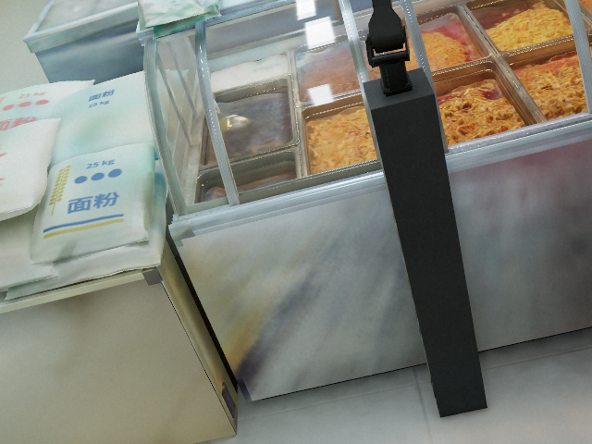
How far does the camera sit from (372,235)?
1.994m

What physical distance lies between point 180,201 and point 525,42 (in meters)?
1.297

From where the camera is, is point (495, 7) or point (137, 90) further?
point (495, 7)

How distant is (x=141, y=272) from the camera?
6.345 feet

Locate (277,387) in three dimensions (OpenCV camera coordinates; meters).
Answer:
(-0.056, 0.515, 2.318)

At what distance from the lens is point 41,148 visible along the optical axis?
2177 millimetres

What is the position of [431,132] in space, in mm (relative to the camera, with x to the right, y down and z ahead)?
(299, -197, 1643)

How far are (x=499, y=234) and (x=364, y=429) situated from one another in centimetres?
71.8

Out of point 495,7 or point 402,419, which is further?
point 495,7

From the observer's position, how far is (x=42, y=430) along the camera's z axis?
228.2cm

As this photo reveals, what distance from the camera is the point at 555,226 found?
6.582 ft

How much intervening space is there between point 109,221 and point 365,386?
97.1 cm

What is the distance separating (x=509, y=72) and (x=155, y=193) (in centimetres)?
110.6

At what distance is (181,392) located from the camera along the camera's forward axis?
2215 millimetres

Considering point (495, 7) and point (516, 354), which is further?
point (495, 7)

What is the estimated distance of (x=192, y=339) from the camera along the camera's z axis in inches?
83.24

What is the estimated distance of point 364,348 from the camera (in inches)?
88.16
